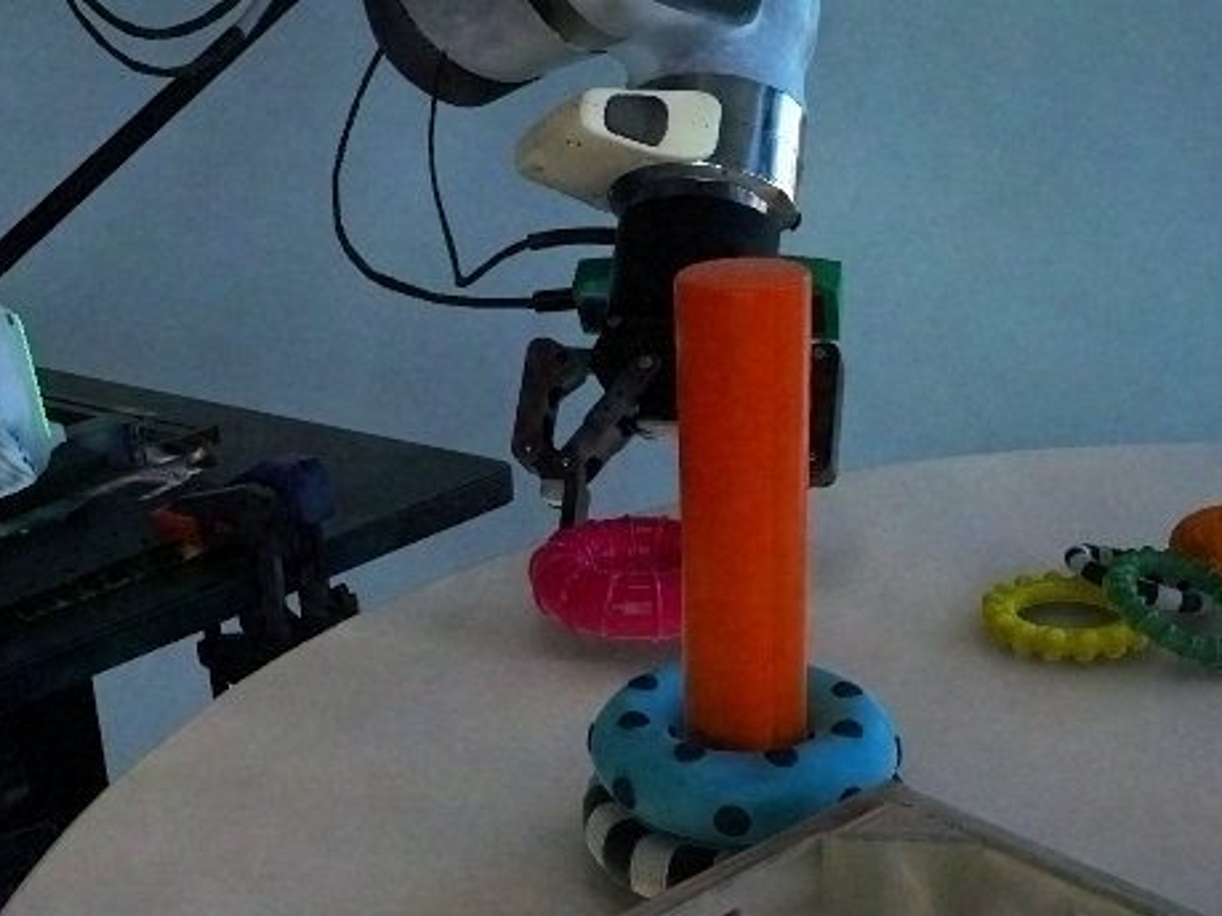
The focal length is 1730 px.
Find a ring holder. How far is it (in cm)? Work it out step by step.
Pixel: (730, 637)
Edge pixels: (681, 505), (806, 505)
Span in pixels = 806 − 681 = 125 px
Real span ≈ 3.7 cm
Depth = focal length × real span / span in pixels = 1730 × 3.7 / 125 = 51.2 cm
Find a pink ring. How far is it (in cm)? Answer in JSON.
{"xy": [637, 600], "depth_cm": 69.8}
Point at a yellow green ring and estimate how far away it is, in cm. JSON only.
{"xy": [1013, 597], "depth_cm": 71.5}
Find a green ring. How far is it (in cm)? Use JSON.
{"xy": [1132, 608], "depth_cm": 66.2}
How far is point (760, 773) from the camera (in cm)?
51.6
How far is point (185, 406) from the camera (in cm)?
125.2
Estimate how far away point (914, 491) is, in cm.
87.4
